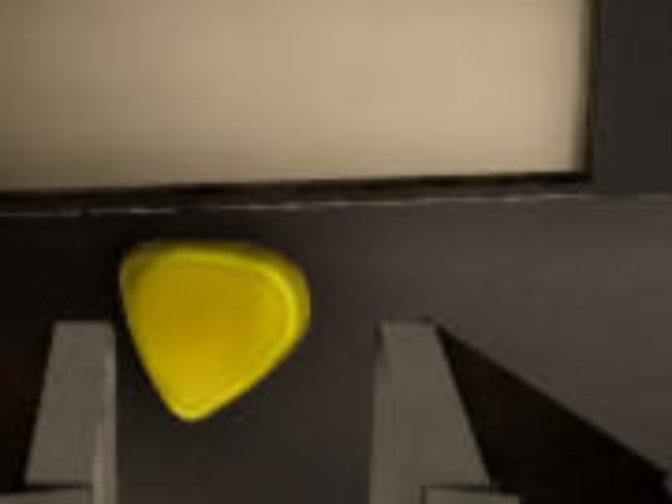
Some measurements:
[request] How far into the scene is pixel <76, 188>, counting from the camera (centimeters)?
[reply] 20.5 cm
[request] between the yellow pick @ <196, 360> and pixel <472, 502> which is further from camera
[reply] the yellow pick @ <196, 360>
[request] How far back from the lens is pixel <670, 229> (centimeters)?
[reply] 22.0 cm
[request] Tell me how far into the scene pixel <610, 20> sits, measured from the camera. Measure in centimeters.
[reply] 20.0 cm
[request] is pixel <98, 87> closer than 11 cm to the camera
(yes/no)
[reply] no
